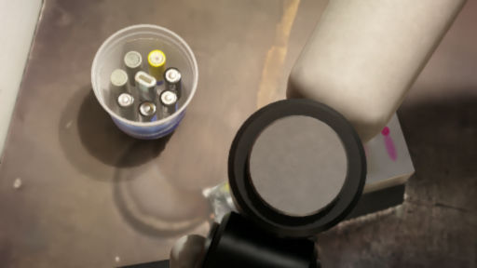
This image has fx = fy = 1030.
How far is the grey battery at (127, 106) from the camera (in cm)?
84.8
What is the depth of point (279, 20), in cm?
88.2
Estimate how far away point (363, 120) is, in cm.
48.0
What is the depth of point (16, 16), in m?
0.798
